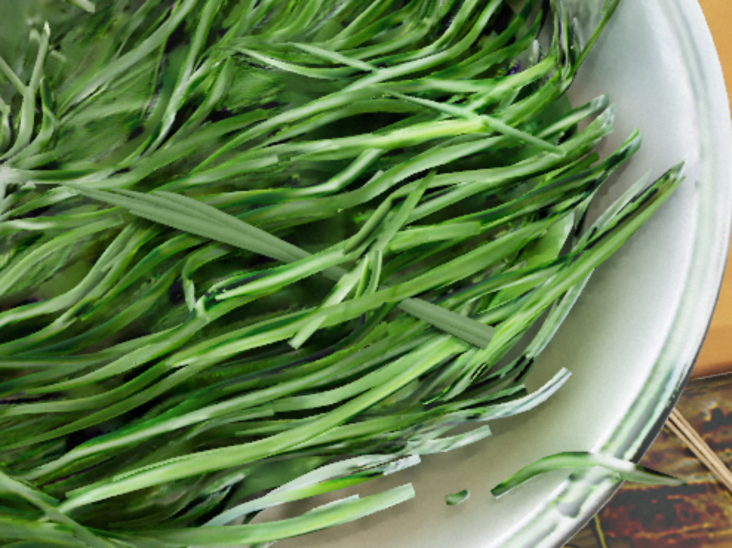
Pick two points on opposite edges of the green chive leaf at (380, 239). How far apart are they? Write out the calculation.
Physical size ≈ 7.1 cm
Edges: (326, 306), (436, 172)
Size in the image = √((436 − 326)² + (306 − 172)²) = 173 px
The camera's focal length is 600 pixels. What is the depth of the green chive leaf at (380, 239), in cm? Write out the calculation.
Distance from the camera = focal length × physical size / size in the image = 600 × 7.1 / 173 = 24.6 cm
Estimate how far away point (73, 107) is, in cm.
31.6
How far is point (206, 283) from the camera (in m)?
0.259
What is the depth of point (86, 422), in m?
0.211
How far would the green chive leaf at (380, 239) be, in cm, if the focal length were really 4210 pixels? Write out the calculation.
Distance from the camera = focal length × physical size / size in the image = 4210 × 7.1 / 173 = 172.8 cm
